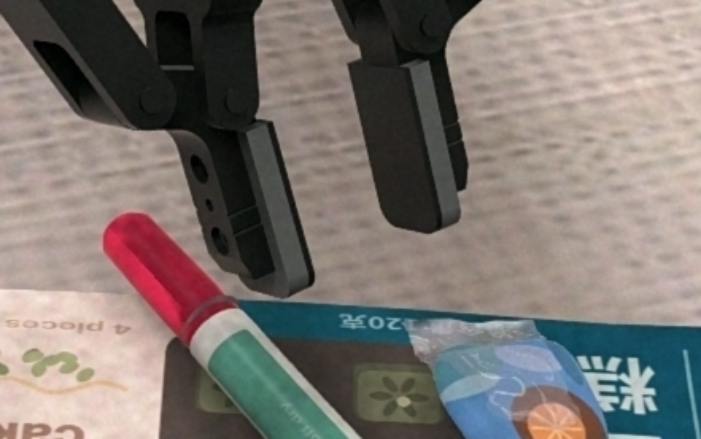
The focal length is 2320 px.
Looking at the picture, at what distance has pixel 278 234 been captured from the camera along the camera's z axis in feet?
1.559

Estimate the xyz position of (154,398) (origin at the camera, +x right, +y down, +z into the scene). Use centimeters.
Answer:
(-4.6, 4.2, 54.9)

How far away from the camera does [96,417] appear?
54.3 centimetres

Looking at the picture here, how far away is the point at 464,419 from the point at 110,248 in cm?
10.0

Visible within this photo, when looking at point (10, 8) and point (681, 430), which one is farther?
point (681, 430)

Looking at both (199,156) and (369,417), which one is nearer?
(199,156)

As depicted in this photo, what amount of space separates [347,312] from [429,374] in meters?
0.028

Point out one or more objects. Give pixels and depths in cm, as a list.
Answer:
- small blue packet (546, 395): 54.2 cm

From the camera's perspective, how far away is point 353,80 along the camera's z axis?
505mm

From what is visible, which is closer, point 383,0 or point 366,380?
point 383,0

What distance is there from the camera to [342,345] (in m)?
0.567

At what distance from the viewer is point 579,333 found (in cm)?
57.8

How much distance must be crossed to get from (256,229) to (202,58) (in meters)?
0.039

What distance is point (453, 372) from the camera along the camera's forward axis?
0.550 m

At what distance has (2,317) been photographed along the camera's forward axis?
56.5cm

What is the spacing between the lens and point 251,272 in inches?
18.79

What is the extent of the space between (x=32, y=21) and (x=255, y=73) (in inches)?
1.82

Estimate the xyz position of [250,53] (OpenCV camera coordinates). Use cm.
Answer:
(-2.0, -3.3, 46.5)
